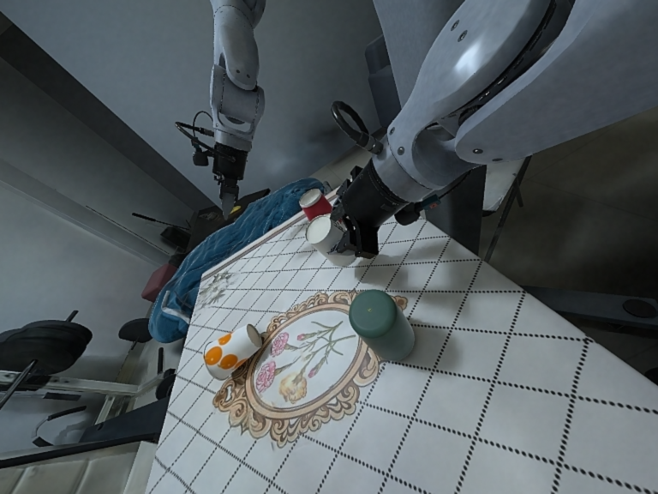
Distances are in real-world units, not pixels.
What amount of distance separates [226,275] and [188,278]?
1.106 meters

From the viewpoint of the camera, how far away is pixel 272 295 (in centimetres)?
49.8

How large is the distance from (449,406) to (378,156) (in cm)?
30.2

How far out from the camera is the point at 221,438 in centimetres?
33.7

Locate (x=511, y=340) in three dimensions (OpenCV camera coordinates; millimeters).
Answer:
(231, 118, 247)

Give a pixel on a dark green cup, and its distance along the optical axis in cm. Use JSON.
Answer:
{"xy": [391, 343], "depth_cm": 24.3}

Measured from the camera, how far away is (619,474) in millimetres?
167

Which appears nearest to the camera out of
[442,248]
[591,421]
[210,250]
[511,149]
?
[511,149]

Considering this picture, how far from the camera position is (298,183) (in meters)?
1.613

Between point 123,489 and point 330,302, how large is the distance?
1049 millimetres

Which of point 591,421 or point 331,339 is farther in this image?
point 331,339

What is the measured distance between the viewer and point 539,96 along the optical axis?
0.095 metres

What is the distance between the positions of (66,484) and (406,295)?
118.8 cm

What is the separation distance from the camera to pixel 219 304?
1.882 feet

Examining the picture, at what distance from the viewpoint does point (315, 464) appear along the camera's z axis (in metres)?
0.260

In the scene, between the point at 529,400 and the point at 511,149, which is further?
the point at 529,400

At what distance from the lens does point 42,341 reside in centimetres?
113.7

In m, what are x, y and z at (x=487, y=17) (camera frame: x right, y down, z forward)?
(0.084, -0.122, 0.104)
